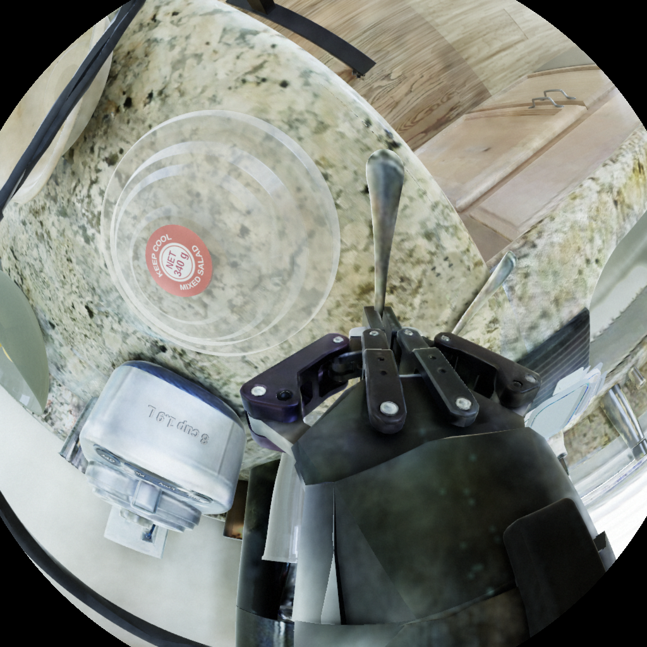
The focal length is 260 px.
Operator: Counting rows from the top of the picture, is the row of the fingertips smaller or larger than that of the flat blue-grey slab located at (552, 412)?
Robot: smaller
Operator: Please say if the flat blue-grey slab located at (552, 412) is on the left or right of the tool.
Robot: right
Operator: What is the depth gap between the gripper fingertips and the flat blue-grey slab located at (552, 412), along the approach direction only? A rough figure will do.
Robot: 0.06 metres
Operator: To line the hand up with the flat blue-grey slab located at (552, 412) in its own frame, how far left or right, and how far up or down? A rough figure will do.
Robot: right by 0.35 metres, down by 0.19 metres
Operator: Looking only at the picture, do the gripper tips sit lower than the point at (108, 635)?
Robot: no
